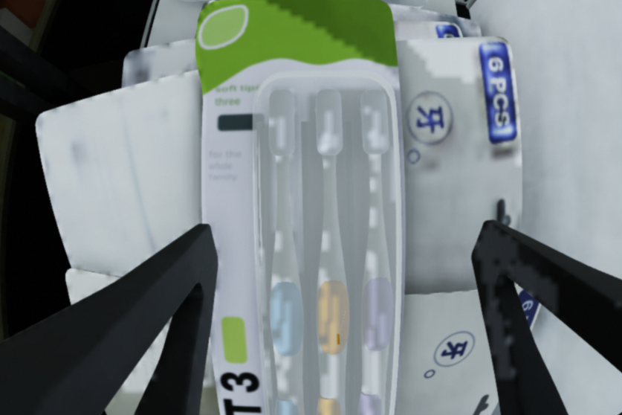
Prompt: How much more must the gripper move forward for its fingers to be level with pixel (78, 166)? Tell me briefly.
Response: Approx. 5.0 cm.

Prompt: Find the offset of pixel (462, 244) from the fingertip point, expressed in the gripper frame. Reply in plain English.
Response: Estimate: 6.4 cm to the right, 5.0 cm down and 4.8 cm forward.

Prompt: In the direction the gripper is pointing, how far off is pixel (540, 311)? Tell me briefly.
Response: 2.6 cm more.

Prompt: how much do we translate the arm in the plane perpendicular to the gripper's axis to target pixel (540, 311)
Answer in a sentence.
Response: The offset is 12.5 cm to the right and 9.1 cm down.

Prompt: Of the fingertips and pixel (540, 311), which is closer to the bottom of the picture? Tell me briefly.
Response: Pixel (540, 311) is nearer the bottom of the picture than the fingertips.

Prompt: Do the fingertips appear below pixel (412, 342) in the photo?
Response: No.

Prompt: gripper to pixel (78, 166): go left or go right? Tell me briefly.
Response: The answer is left.

